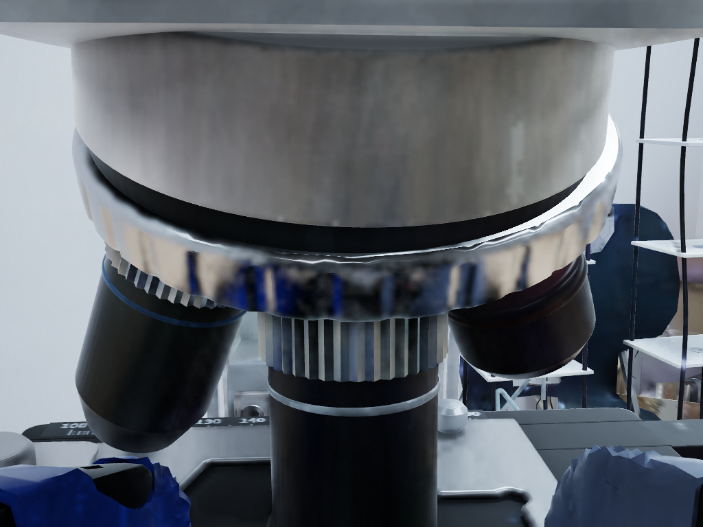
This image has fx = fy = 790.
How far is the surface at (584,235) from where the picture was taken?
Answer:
Its depth is about 9.1 cm.
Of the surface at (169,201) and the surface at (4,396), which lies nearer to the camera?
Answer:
It's the surface at (169,201).
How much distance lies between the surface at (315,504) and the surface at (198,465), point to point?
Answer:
I get 6.8 cm.
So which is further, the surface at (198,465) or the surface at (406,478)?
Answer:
The surface at (198,465) is further.
